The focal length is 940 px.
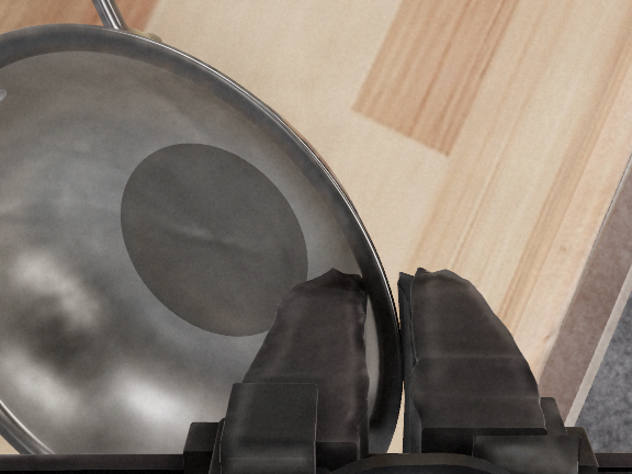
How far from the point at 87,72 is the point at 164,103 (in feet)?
0.05

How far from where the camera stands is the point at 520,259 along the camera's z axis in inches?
10.45

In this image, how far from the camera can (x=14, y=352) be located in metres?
0.19

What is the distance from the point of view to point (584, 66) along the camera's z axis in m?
0.27

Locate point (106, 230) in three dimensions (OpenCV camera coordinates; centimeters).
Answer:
(-4.3, -0.1, 19.3)

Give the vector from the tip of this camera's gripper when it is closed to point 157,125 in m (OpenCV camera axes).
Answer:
(-0.040, -0.036, 0.022)

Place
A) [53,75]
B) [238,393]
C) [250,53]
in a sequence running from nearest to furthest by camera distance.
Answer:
[238,393] < [53,75] < [250,53]

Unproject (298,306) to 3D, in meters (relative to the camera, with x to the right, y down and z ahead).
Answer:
(-0.003, 0.010, 0.139)

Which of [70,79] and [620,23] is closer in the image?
[70,79]

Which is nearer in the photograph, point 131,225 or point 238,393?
point 238,393

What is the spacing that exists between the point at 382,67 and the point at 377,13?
1.5 centimetres

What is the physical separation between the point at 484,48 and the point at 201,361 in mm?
129

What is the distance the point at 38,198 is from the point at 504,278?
13.4cm

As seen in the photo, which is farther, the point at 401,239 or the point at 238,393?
the point at 401,239

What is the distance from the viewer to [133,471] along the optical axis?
0.12 metres

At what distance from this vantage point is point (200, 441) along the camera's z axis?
0.12m

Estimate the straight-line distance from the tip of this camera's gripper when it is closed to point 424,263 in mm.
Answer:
110

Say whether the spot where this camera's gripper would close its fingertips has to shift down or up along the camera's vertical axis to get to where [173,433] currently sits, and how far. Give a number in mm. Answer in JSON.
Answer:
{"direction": "down", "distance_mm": 25}

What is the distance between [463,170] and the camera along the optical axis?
10.44 inches

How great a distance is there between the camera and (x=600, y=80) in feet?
0.89

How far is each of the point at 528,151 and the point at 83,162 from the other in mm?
135

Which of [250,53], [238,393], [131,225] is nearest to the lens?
[238,393]

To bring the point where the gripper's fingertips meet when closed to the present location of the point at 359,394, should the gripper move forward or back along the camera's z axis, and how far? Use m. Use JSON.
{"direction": "back", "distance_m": 0.037}

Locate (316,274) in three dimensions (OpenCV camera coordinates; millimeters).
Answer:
(0, 7, 177)

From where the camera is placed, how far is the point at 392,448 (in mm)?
258

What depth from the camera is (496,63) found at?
10.55 inches

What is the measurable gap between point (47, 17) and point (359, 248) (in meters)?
0.15
